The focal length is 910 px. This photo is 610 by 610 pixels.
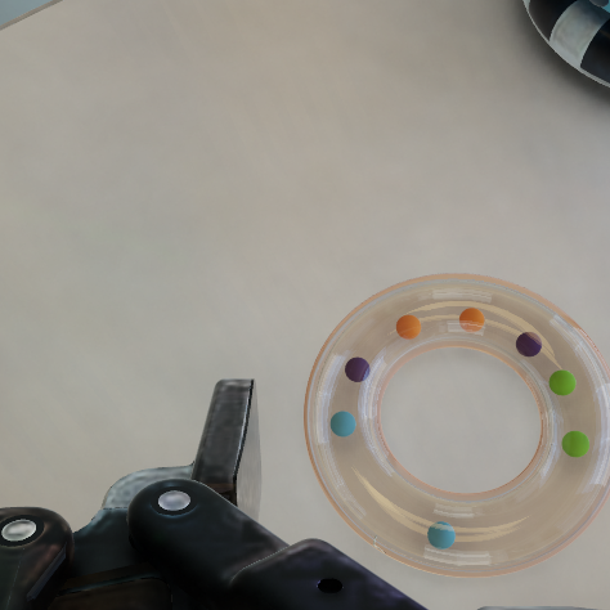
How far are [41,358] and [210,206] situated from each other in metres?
0.07

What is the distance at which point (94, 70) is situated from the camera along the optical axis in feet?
1.04

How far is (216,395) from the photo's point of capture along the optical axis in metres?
0.15

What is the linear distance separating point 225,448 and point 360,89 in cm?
20.3

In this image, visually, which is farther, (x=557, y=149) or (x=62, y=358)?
(x=557, y=149)

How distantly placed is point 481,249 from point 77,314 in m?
0.12

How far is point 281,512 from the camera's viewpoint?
9.77 inches

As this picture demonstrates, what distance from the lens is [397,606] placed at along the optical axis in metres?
0.09

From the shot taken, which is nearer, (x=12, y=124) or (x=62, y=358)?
(x=62, y=358)

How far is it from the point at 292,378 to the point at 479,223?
76 mm

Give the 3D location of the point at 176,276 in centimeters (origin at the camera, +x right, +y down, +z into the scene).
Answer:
(-4.0, -0.9, 28.1)

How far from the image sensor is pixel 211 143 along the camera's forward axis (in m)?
0.30

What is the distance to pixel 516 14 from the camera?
0.32m

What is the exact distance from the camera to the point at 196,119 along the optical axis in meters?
0.31

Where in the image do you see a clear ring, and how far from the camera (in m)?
(404, 331), 0.248 m

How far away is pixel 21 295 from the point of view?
28.0 cm

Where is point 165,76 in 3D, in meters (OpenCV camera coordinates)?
(-0.048, -0.079, 0.315)

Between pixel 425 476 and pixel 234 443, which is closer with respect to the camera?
pixel 234 443
